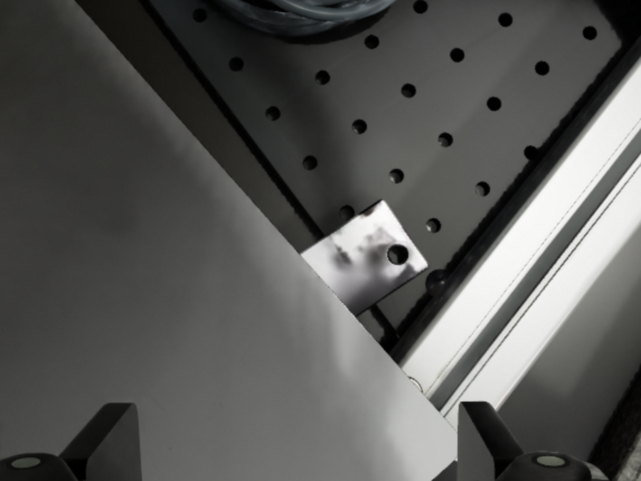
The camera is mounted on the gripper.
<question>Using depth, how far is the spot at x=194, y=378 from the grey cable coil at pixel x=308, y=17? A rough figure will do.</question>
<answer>14 cm</answer>
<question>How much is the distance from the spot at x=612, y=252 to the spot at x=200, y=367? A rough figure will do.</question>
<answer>15 cm</answer>
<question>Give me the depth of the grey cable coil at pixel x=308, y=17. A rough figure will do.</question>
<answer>32 cm</answer>
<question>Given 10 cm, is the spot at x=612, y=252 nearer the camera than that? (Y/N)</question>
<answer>N</answer>
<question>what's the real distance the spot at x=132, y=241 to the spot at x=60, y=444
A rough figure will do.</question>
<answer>7 cm</answer>
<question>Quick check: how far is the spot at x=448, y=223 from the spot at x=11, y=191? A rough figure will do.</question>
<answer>17 cm</answer>
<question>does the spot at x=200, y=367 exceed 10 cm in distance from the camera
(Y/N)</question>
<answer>Y</answer>
